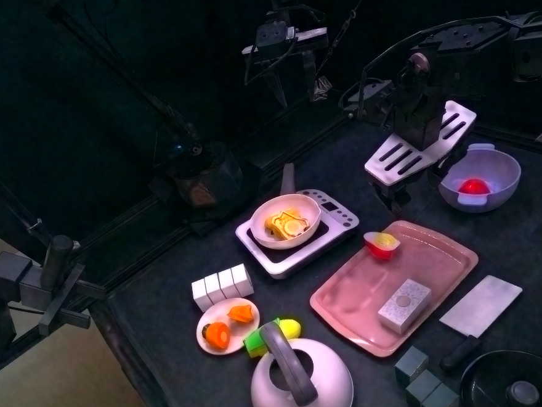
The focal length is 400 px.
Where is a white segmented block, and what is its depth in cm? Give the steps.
Position in the image: (241, 271)
Opposite edges: (236, 265), (247, 295)
Size in pixels = sqrt((247 - 236)^2 + (295 - 265)^2) = 32 px
Physical size: about 5.1 cm
Distance = focal length * physical size / size in pixels = 400 * 5.1 / 32 = 63.7 cm
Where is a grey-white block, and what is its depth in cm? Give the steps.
Position in the image: (414, 294)
Opposite edges: (386, 326), (422, 284)
Size in pixels = sqrt((422 - 386)^2 + (326 - 284)^2) = 55 px
Physical size: about 7.5 cm
Distance = focal length * physical size / size in pixels = 400 * 7.5 / 55 = 54.5 cm
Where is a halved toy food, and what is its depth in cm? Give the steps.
Position in the image: (376, 244)
Opposite edges: (363, 236), (395, 252)
Size in pixels = sqrt((395 - 363)^2 + (252 - 236)^2) = 36 px
Physical size: about 5.4 cm
Distance = focal length * physical size / size in pixels = 400 * 5.4 / 36 = 60.0 cm
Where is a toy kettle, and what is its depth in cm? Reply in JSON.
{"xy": [302, 391], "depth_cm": 40.5}
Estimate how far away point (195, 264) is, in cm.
73.1
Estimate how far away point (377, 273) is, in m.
0.603
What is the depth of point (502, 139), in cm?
73.5
